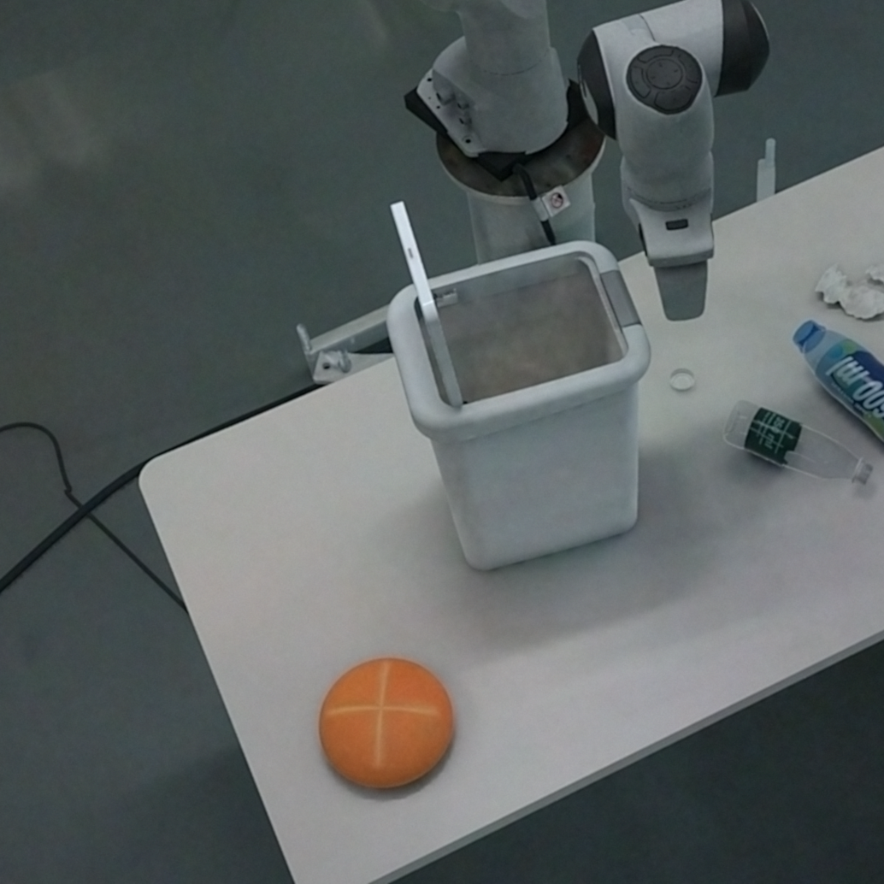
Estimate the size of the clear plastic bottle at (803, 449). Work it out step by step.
Real size ≈ 17.6 cm
Edge pixels: (728, 417), (870, 478)
Size in the image = sqrt((870 - 728)^2 + (478 - 417)^2) = 155 px
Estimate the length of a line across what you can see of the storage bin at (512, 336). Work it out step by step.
Real size ≈ 25.5 cm
Edge pixels: (406, 396), (645, 331)
Size in the image = sqrt((645 - 406)^2 + (396 - 331)^2) = 248 px
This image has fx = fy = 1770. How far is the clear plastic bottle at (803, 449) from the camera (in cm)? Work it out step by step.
Distance from the camera = focal length * real size / size in the image = 1770 * 17.6 / 155 = 201.0 cm
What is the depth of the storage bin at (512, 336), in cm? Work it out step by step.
Distance from the camera = focal length * real size / size in the image = 1770 * 25.5 / 248 = 182.0 cm
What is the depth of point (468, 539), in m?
2.013
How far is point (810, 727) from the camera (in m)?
2.700
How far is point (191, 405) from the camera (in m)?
3.192
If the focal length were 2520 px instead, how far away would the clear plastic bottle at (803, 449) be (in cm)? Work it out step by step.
Distance from the camera = focal length * real size / size in the image = 2520 * 17.6 / 155 = 286.1 cm
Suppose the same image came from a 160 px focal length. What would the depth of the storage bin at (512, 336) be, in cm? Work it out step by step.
Distance from the camera = focal length * real size / size in the image = 160 * 25.5 / 248 = 16.5 cm
